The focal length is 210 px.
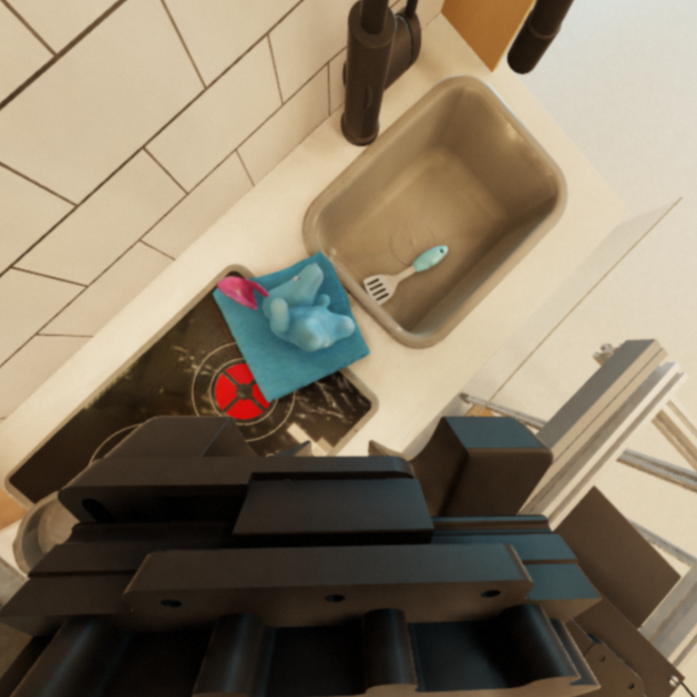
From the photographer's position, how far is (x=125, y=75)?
0.100m

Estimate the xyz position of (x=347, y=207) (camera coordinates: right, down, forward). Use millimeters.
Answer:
(-1, -151, 227)

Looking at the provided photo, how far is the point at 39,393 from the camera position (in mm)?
185

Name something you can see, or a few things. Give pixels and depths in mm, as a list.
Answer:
- spatula [422, 259]: 266 mm
- blue plush toy [294, 310]: 158 mm
- tap lever [409, 17]: 153 mm

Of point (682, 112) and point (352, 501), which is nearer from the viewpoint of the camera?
point (352, 501)

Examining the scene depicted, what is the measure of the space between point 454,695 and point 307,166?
284 millimetres

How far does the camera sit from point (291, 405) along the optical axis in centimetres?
19.6

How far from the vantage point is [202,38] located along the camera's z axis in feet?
0.356

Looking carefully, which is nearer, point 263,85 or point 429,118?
point 263,85

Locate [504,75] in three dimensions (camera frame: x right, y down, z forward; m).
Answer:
(0.158, -0.275, 0.213)

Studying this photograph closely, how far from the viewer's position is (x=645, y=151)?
811 millimetres

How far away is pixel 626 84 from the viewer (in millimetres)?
804

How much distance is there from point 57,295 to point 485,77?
0.416 metres

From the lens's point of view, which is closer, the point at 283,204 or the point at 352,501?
the point at 352,501

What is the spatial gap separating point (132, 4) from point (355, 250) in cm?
20.6

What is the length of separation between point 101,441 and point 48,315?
111 mm

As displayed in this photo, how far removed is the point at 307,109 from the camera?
0.180m

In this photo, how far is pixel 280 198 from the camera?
199mm
